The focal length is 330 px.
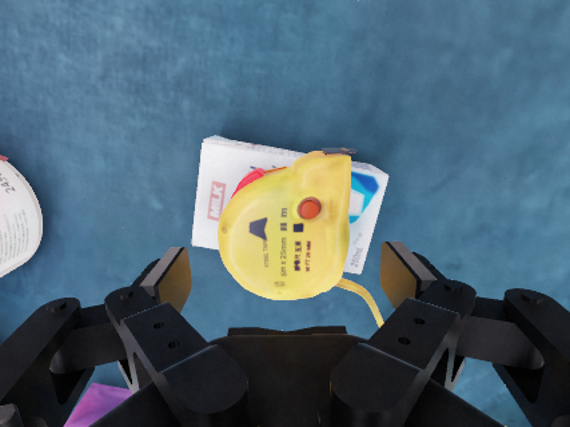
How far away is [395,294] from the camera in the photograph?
0.427ft

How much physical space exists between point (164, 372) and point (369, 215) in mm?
155

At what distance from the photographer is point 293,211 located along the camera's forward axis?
6.18 inches

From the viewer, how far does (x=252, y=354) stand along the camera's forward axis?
3.03 inches

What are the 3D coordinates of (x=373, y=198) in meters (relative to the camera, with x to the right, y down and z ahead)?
(0.050, -0.009, 0.192)

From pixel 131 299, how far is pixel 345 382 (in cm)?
7.1

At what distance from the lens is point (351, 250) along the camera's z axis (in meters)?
0.201

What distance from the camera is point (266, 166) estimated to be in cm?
18.6

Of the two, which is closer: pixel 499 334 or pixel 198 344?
pixel 198 344

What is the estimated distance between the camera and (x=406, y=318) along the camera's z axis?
0.080 metres

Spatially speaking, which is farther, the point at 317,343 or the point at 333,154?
the point at 333,154

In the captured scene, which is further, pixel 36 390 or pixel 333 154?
pixel 333 154

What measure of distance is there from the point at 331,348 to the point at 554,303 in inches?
2.53

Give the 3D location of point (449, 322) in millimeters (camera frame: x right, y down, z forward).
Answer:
(38, 25, 78)

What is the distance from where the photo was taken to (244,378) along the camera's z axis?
0.059m

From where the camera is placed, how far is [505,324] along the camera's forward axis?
9.5 cm
